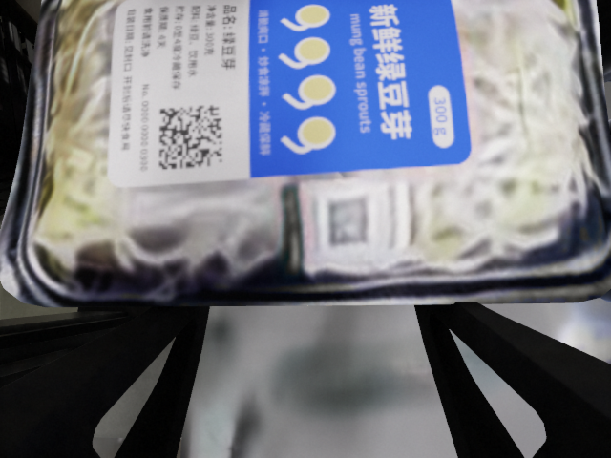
The z-distance from the camera to pixel x=212, y=101 is 8.5 cm.
The estimated depth of pixel x=214, y=68 from the camera is 8.6 cm.
In the comparison between pixel x=202, y=7 and pixel x=608, y=25, the closer to the camera is pixel x=202, y=7.
Looking through the camera, pixel x=301, y=176 is about 8.1 cm away.
In camera coordinates, pixel x=505, y=292 has a depth of 8.6 cm.
Pixel x=417, y=106 has a depth from the camera of 8.4 cm.
